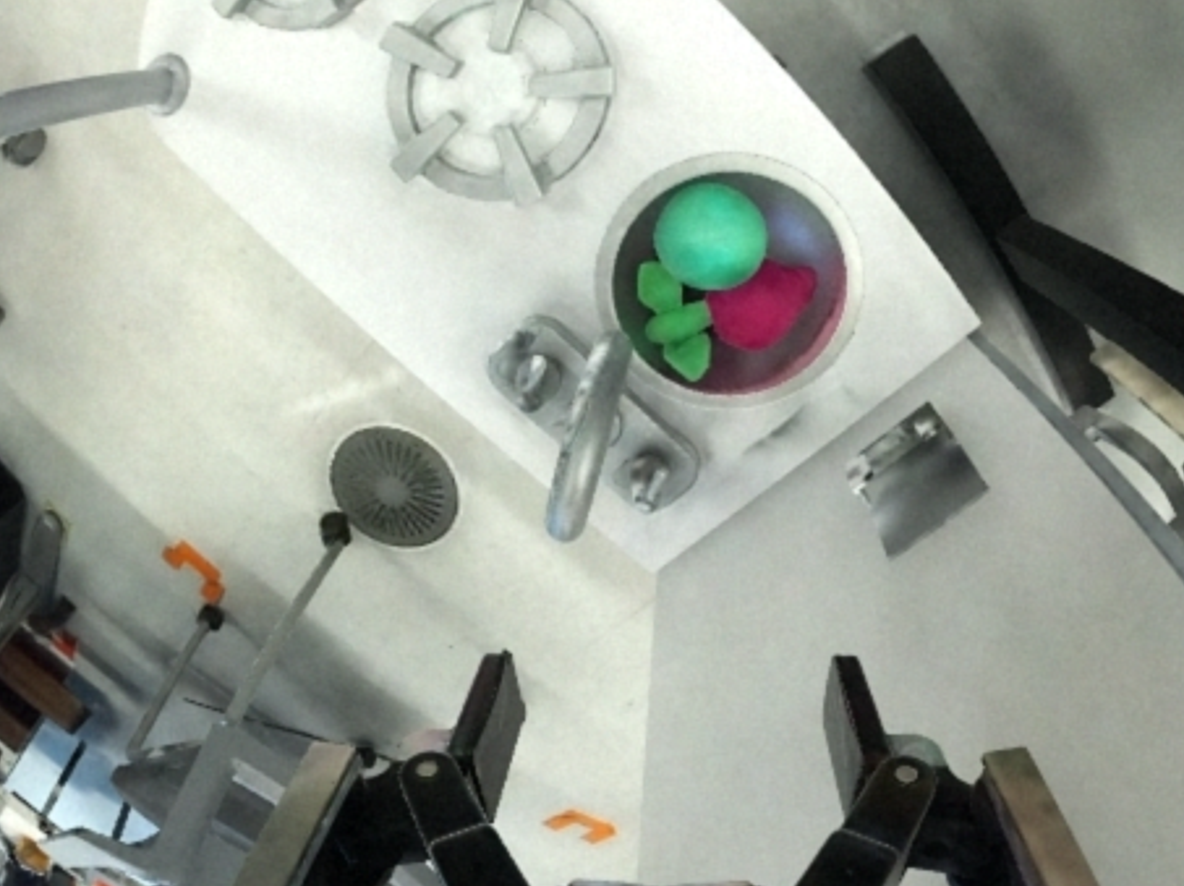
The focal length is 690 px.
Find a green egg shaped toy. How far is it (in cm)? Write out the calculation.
Location: (707, 254)
Endpoints: (653, 236), (765, 236)
Apparent size = 765 - 653 = 112 px
True size: about 6.5 cm
Depth = focal length * true size / apparent size = 690 * 6.5 / 112 = 40.0 cm
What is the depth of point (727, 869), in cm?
27.6
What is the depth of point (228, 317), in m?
0.848
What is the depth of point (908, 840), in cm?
10.1
